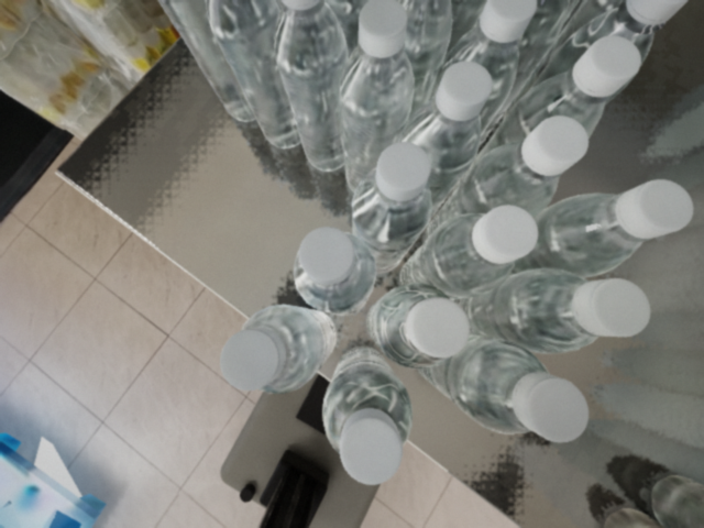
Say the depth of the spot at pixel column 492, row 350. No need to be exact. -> 7 inches
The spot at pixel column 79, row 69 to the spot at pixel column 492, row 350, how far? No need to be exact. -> 49 inches
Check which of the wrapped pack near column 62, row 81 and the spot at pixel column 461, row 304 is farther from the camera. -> The wrapped pack near column 62, row 81
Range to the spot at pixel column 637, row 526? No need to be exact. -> 11 inches
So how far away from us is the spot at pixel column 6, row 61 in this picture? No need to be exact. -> 29 inches
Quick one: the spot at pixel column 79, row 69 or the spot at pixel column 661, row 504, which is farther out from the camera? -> The spot at pixel column 79, row 69
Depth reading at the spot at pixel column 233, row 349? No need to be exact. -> 6 inches
